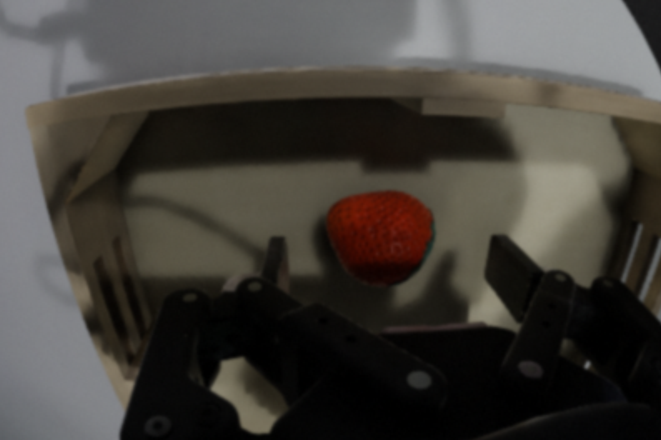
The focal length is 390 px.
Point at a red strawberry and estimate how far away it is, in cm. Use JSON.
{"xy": [357, 230], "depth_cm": 15.1}
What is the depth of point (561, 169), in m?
0.17
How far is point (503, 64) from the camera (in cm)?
15.7
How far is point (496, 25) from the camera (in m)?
0.15
